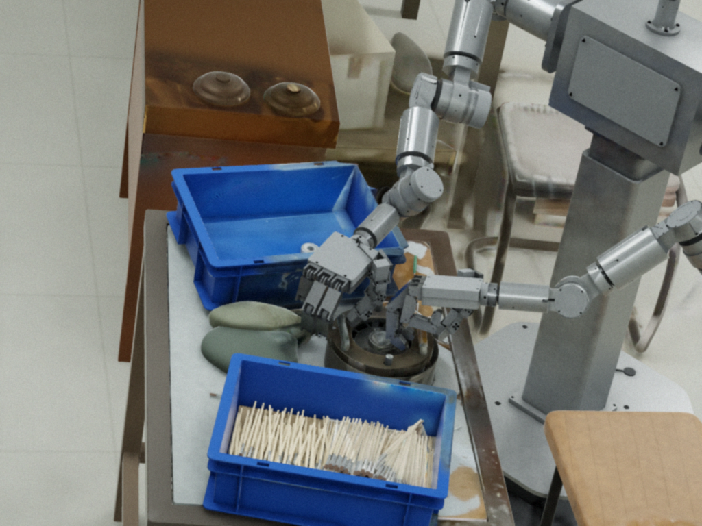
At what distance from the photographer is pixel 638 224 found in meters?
4.193

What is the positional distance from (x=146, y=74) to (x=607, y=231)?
120.5 cm

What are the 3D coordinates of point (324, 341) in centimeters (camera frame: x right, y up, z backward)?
(-4.9, -14.7, -394.8)

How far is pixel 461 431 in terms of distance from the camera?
12.437ft

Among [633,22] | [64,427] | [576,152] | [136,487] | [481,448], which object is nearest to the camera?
[481,448]

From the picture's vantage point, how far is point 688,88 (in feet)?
12.837

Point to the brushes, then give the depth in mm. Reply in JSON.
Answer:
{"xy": [354, 451], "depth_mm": 3611}

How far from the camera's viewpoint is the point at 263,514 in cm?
351.3

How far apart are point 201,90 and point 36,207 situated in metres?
1.001

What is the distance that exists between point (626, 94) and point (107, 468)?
5.041 ft

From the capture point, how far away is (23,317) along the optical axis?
5.184m

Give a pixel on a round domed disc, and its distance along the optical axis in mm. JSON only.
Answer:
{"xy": [293, 95], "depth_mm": 4758}

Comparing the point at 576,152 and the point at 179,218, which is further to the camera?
the point at 576,152

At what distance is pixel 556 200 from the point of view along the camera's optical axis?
17.053 feet

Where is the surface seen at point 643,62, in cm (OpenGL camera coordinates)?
(55.0, 37.7, -396.1)

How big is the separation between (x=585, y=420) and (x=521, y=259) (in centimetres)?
160.3

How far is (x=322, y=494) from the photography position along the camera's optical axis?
137.21 inches

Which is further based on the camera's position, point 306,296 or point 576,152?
point 576,152

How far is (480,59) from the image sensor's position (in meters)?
4.121
